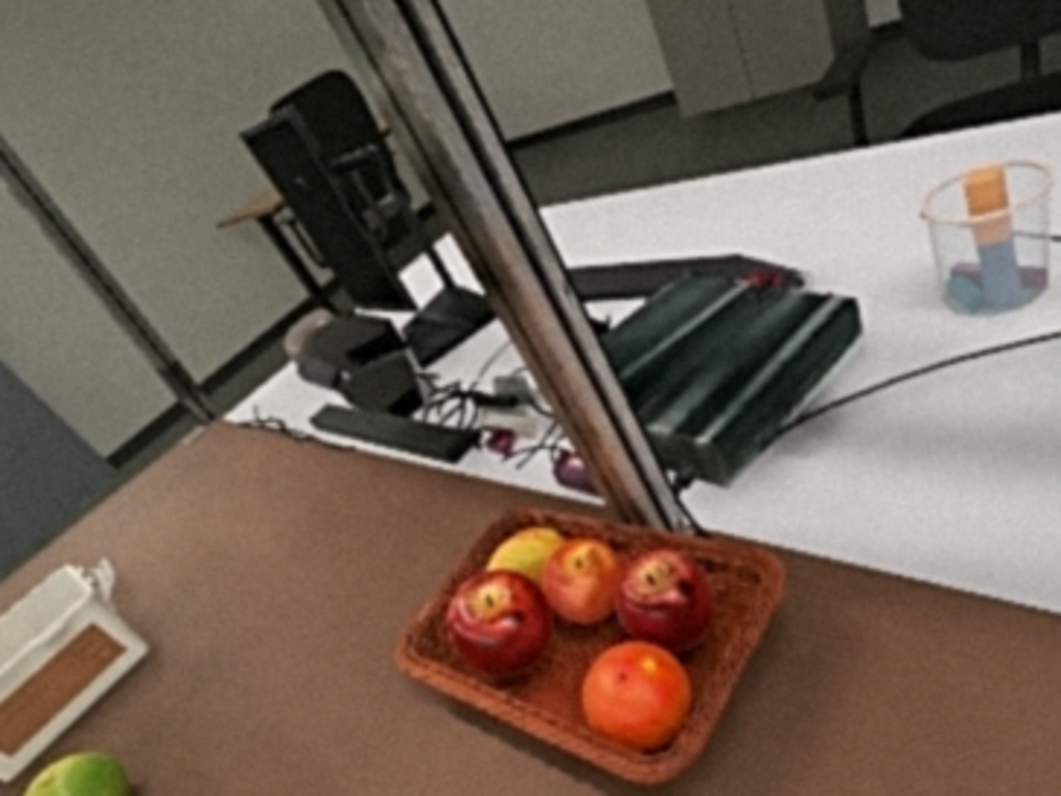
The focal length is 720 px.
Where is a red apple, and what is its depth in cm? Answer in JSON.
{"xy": [502, 642], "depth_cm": 54.5}
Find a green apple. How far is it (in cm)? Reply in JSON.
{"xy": [97, 782], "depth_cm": 67.1}
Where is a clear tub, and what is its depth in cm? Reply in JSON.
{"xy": [1007, 266], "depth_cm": 64.8}
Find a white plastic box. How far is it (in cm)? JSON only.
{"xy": [39, 683], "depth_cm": 83.0}
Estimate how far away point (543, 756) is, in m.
0.540
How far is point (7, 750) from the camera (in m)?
0.819
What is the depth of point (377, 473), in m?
0.997
